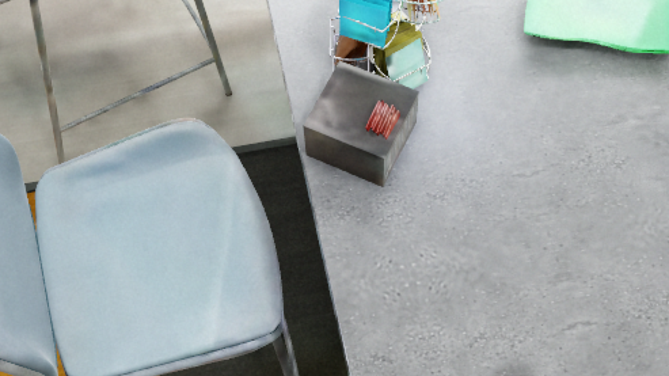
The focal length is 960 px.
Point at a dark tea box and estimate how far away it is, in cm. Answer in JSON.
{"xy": [358, 99], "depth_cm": 138.3}
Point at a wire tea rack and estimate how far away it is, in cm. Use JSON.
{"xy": [371, 54], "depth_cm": 150.6}
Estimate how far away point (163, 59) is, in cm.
268.9
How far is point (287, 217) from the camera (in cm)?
249.9
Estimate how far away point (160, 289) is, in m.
1.751
